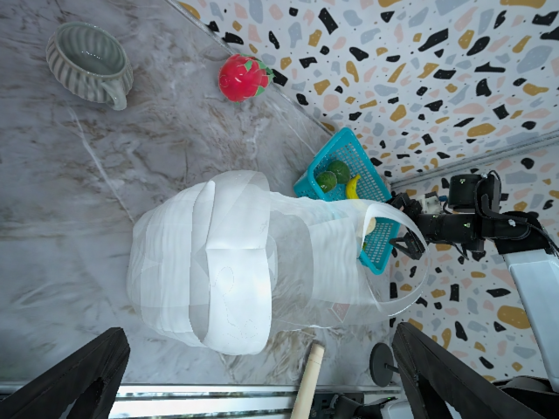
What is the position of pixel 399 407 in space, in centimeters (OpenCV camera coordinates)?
(22.5, 37.0, 44.6)

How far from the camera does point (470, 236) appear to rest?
0.415 metres

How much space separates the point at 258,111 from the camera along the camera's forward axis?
0.616m

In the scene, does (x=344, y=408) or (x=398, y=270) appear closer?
(x=344, y=408)

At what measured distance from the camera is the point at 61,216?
0.341 metres

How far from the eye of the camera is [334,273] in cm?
40.6

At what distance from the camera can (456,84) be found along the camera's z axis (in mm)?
615

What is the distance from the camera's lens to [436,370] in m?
0.069

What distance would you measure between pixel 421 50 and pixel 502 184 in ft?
1.698

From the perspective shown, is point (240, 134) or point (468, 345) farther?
point (468, 345)

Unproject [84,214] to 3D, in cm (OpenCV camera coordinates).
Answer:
(-29.3, 0.7, 35.8)

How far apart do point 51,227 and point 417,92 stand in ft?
2.760

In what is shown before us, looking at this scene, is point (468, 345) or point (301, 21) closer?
point (301, 21)

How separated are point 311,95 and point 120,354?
0.771 m

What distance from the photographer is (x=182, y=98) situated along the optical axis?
19.40 inches

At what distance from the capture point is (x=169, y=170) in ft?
1.466

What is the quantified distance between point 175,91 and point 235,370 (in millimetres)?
561
